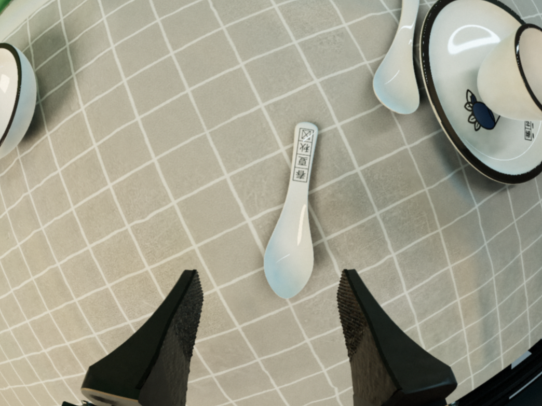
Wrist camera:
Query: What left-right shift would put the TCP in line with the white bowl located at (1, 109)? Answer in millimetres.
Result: left: 282 mm
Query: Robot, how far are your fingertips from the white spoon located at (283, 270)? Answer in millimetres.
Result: approx. 85 mm
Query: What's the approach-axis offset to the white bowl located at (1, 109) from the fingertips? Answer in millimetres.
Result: approx. 132 mm
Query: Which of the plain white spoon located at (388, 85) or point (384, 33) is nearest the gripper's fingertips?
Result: the plain white spoon located at (388, 85)
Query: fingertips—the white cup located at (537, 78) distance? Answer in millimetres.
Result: approx. 279 mm
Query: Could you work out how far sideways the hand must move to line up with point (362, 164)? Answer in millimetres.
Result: right: 71 mm
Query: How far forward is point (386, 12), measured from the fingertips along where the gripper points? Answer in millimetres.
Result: approx. 177 mm
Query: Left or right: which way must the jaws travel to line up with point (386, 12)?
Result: right
